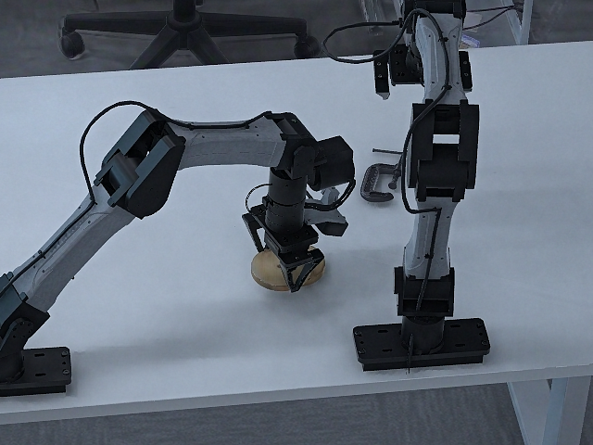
Camera distance of the spot at (195, 194) in m? Reply in plain English.
Answer: The spot at (195, 194) sits about 3.55 metres away.
How much distance separates the camera from the spot at (326, 234) in m? Reply in plain English.
Answer: Around 3.33 metres.
How far off is the spot at (286, 98) from whoever took this picture in m? Reply in plain English.
Answer: Close to 3.74 metres.
What depth does the camera see the spot at (467, 226) at in m? Reply in plain English.
Answer: It's about 3.52 metres away.
